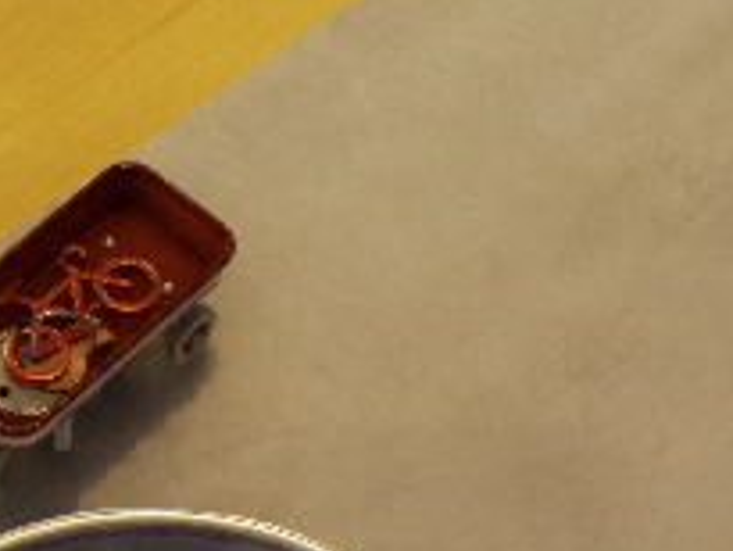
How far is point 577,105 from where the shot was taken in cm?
80.0

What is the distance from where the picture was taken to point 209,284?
0.700m

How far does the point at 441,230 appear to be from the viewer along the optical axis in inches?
30.04

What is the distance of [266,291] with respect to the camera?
74.1 centimetres

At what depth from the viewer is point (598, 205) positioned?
0.777 metres

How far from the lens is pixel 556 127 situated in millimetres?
793

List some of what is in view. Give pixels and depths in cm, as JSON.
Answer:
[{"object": "red bicycle key fob", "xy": [87, 327], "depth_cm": 68.2}, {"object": "round key tag", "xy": [23, 406], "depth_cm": 67.4}, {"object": "red toy wagon", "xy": [180, 223], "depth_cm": 71.3}]

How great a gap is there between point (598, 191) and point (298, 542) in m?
0.222

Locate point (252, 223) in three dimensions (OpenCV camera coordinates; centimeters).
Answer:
(-3.7, -1.7, 75.6)

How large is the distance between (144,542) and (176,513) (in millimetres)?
11

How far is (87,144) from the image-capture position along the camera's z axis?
1.735m

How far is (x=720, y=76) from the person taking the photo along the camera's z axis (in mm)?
814

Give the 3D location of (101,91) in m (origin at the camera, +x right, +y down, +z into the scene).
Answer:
(-0.201, -0.141, 1.766)
